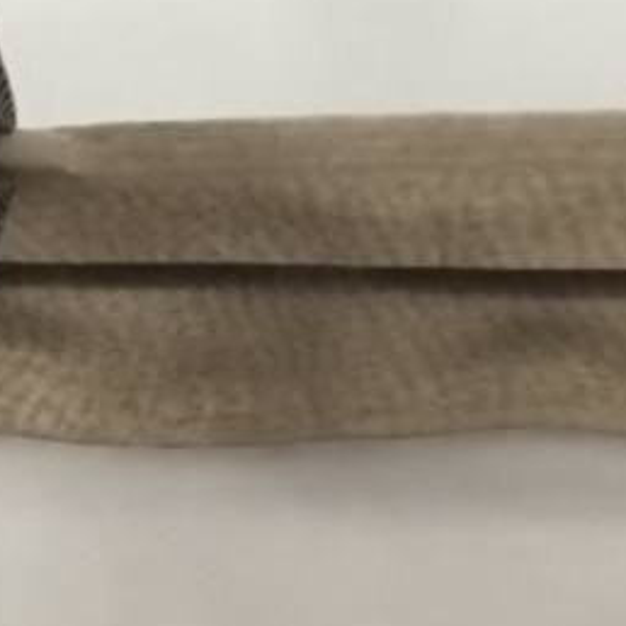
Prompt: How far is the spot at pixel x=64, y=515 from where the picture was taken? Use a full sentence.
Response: Along the camera's viewing axis, the spot at pixel x=64, y=515 is 220 millimetres out.

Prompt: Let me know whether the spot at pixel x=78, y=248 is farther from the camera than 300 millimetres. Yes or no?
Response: No

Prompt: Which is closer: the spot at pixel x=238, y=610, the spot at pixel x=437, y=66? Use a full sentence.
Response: In the depth comparison of the spot at pixel x=238, y=610 and the spot at pixel x=437, y=66, the closer one is the spot at pixel x=238, y=610.

